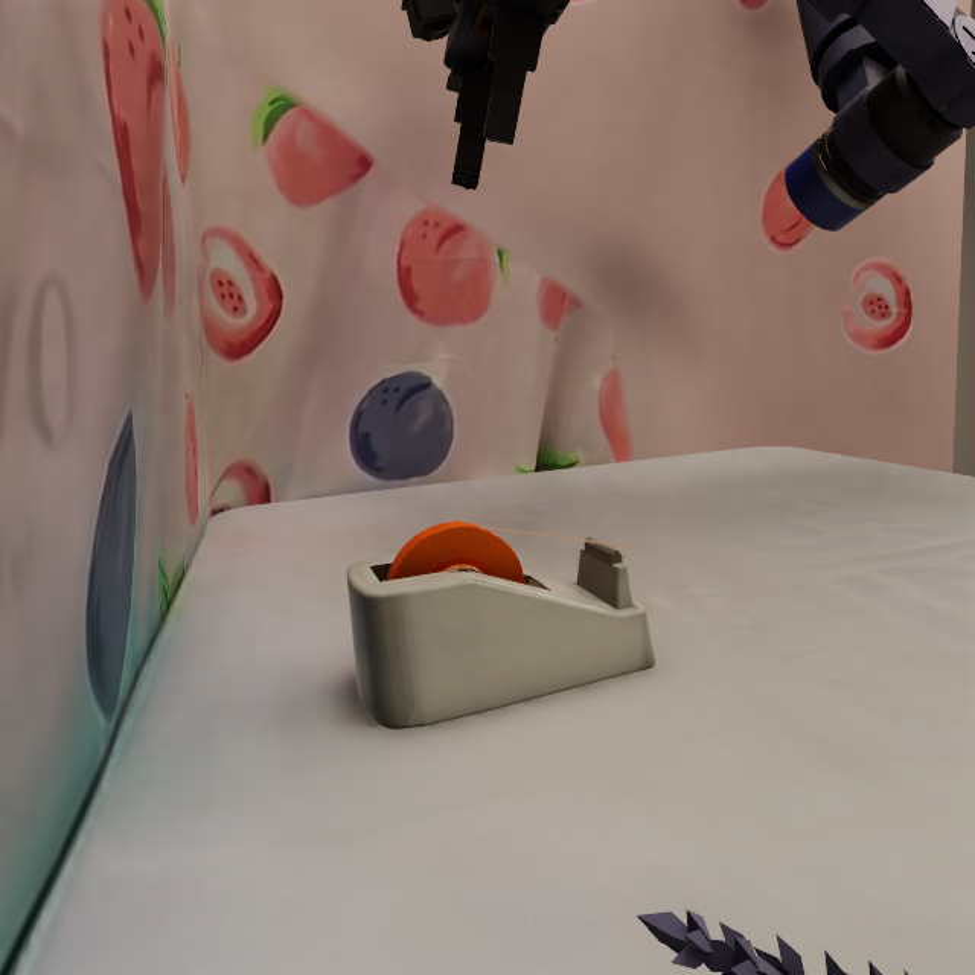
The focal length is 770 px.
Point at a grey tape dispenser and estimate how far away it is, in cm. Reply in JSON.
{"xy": [425, 651], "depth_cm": 27.7}
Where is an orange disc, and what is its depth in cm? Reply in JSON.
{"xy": [497, 562], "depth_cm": 30.7}
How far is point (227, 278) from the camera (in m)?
0.661
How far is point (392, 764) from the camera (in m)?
0.255
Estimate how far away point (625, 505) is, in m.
0.615
